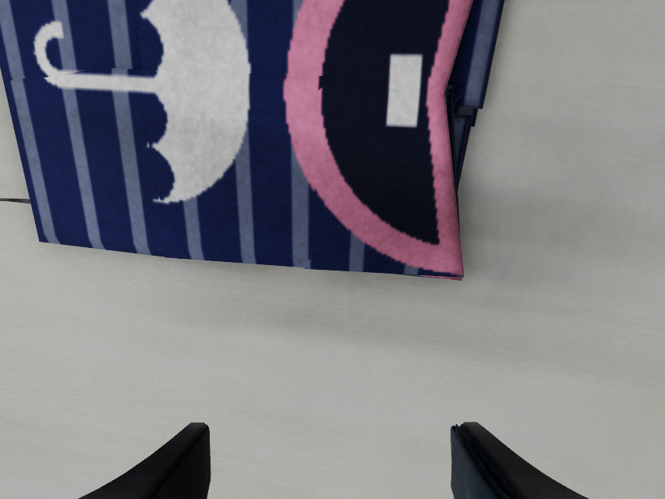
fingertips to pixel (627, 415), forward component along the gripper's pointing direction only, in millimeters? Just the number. 116
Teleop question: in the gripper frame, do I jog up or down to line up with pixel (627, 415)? down
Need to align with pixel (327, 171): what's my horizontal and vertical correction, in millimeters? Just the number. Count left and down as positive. (3, -89)
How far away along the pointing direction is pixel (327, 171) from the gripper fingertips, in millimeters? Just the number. 72
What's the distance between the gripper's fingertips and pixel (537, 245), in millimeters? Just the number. 153
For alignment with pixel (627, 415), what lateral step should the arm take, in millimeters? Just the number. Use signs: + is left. -173
